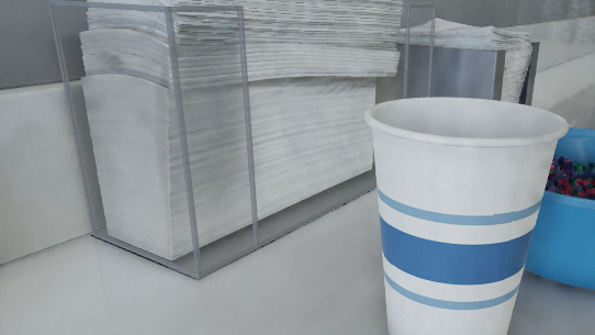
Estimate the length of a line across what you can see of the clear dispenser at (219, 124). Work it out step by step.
Real span ≈ 15.4 cm
Opposite edges: (197, 5), (244, 255)
Apparent span = √((244 − 197)² + (255 − 5)²) = 254 px
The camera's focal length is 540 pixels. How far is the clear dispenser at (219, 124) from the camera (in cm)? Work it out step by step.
Distance = focal length × real span / apparent span = 540 × 15.4 / 254 = 32.7 cm
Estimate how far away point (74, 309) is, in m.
0.29
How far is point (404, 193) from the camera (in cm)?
22.5
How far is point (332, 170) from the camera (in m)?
0.47
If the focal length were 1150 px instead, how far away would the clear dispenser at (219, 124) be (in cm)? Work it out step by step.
Distance = focal length × real span / apparent span = 1150 × 15.4 / 254 = 69.7 cm
